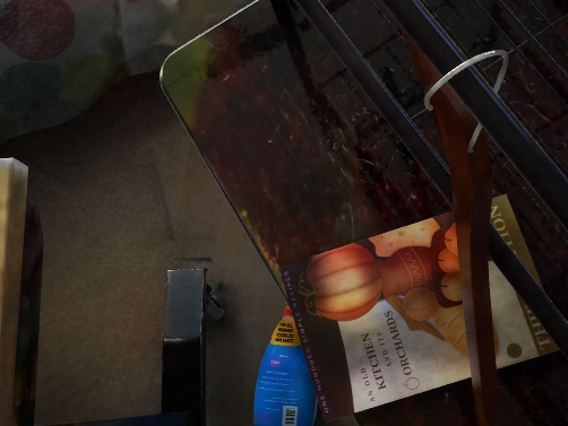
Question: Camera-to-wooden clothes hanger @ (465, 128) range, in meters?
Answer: 0.409 m

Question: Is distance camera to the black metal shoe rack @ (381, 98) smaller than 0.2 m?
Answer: no

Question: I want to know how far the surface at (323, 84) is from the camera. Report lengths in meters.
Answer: 0.685 m

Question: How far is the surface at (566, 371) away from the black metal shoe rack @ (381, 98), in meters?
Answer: 0.274 m

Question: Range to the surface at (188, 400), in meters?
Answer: 1.300 m

